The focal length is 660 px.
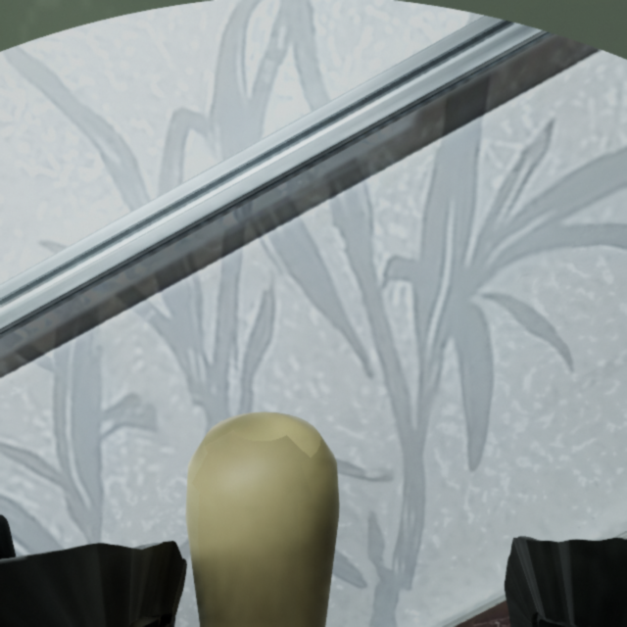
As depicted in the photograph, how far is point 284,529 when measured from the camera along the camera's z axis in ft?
0.28

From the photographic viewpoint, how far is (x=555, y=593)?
0.09m

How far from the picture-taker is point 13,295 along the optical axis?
0.49 meters

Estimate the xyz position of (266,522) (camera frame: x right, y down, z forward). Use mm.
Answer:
(-6, 27, 83)

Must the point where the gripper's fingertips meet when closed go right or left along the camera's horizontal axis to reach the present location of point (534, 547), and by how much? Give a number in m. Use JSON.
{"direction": "right", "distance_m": 0.026}

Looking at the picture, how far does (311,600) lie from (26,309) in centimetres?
44.3

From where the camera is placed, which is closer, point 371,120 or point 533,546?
point 533,546

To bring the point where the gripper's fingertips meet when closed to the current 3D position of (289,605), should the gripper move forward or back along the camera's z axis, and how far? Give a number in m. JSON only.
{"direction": "back", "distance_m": 0.017}

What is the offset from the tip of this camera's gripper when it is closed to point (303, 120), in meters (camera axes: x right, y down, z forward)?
(-0.012, -0.182, 0.360)

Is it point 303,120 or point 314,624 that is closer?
point 314,624

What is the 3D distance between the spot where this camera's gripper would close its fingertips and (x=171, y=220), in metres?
0.40

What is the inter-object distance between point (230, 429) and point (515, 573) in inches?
2.00

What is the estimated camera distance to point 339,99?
46.5cm

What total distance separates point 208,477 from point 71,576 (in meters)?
0.03

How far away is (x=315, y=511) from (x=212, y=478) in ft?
0.05

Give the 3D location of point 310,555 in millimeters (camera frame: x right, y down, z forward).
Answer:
(0, 32, 87)

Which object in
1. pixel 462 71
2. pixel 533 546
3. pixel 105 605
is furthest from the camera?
pixel 462 71

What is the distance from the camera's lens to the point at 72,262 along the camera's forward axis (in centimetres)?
48.5

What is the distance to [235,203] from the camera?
47.9cm

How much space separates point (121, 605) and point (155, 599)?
14mm

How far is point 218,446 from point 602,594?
1.94 inches

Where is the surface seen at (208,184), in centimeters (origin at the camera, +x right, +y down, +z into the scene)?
(-7.6, -9.3, 47.1)

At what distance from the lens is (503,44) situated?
0.46 meters

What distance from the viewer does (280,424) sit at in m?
0.09

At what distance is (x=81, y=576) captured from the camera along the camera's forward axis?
0.214ft

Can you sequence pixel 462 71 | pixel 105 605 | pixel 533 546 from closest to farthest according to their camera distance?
pixel 105 605 → pixel 533 546 → pixel 462 71

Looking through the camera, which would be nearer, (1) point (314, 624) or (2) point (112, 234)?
(1) point (314, 624)
